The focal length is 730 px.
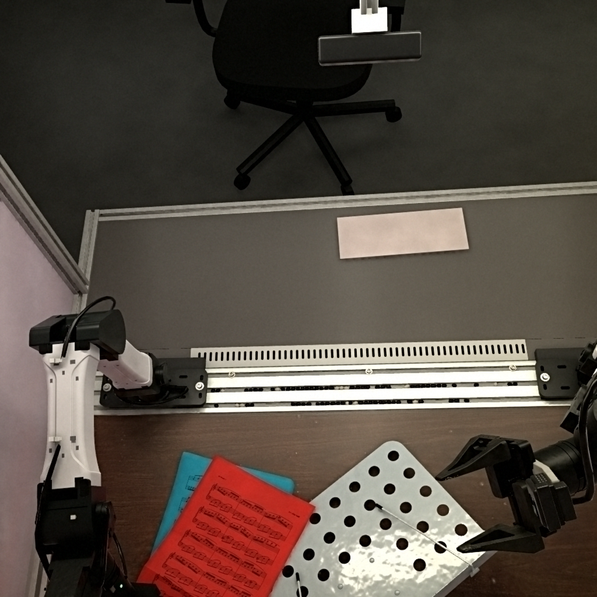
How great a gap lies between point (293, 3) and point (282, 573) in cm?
169.9

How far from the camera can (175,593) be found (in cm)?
120.6

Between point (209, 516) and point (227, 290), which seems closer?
point (209, 516)

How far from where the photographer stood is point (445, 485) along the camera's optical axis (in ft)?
4.17

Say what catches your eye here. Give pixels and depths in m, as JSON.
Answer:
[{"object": "music stand", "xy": [379, 566], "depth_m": 1.166}, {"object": "blue music sheet", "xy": [186, 471], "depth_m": 1.315}, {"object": "pale flat rectangle", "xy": [357, 232], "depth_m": 1.514}]

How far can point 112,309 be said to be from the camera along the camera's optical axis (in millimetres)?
1052

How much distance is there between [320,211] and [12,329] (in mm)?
662

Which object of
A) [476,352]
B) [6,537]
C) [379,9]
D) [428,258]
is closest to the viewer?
[379,9]

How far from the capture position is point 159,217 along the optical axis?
1.58m

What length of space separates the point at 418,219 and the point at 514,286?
237 mm

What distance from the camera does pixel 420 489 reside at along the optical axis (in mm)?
1226

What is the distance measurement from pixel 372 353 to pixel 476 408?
0.22m

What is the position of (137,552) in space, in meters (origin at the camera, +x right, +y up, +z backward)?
(-0.278, -0.439, -1.263)

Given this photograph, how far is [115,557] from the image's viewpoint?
1263mm

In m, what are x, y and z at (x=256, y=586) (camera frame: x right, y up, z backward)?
(-0.069, -0.471, -1.197)

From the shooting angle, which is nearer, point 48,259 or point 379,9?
point 379,9

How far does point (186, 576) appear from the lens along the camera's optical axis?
1218mm

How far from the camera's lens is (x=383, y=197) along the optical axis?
5.097 feet
